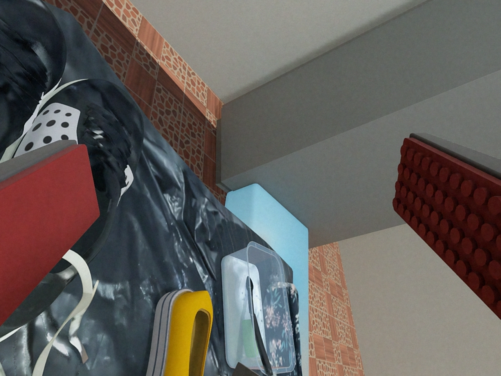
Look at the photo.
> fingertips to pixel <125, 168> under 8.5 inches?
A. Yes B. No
B
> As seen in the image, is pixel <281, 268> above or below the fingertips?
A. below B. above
A
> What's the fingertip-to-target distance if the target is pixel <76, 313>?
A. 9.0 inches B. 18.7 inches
A
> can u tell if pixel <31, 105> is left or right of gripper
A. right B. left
B
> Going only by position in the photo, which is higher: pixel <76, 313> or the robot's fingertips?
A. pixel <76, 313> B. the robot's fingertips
B
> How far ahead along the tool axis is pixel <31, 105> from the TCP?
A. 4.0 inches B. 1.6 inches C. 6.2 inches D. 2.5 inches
C
